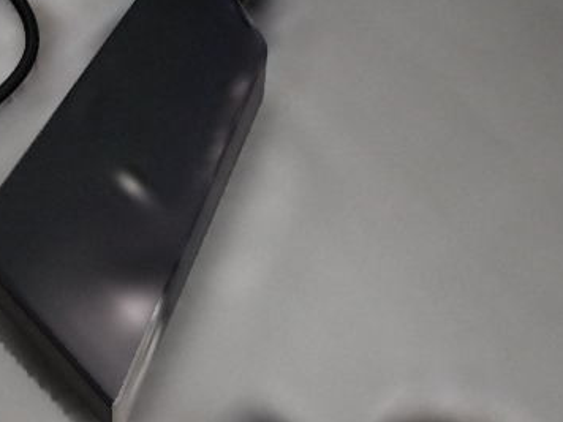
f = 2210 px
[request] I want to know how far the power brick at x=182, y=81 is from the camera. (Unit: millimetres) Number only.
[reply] 593
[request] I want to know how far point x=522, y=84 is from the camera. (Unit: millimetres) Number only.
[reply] 630
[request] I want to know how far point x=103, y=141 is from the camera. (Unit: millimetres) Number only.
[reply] 585
